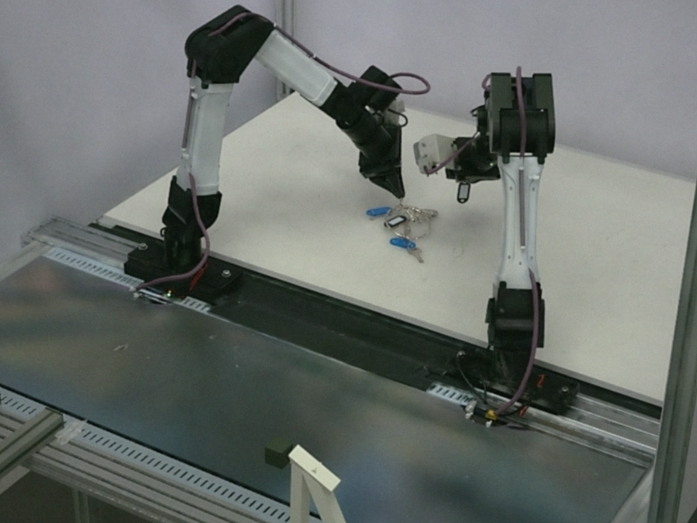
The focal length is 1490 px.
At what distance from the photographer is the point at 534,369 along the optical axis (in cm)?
223.9

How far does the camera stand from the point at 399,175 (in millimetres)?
2680

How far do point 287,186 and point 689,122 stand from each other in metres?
0.768

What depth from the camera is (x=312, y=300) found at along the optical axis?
8.193 feet

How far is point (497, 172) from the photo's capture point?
2.566 metres

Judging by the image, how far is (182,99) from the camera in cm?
295.2

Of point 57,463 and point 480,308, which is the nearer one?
point 57,463

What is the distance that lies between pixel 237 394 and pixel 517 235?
479mm

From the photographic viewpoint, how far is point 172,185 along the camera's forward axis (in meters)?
2.453

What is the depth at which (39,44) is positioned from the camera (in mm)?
2538

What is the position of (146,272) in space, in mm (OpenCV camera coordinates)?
(-338, 18, 2494)

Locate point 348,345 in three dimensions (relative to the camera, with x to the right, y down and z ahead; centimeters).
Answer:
(0.0, 13.2, 233.8)

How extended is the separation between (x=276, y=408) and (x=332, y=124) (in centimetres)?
97.5

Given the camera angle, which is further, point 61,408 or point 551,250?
point 551,250

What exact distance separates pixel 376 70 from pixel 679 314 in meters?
0.990

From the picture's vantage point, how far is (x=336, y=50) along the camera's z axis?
316.3cm
